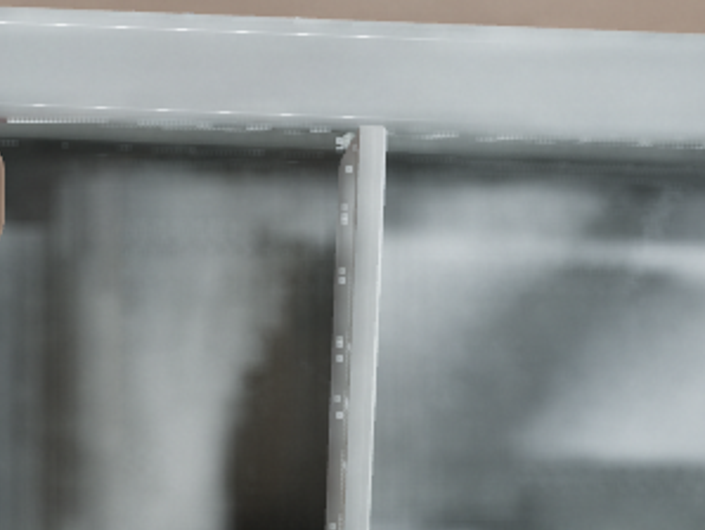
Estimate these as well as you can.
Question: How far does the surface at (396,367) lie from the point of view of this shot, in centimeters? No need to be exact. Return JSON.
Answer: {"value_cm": 9}

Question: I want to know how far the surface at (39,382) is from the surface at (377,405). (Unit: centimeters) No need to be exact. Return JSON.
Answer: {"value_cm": 3}

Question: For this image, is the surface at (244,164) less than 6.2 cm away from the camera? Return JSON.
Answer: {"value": false}

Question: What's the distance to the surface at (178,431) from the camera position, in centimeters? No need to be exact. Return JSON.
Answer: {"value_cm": 9}

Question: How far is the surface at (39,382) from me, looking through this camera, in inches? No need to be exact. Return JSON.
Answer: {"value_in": 4}

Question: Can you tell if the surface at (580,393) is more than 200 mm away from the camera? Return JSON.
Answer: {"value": false}

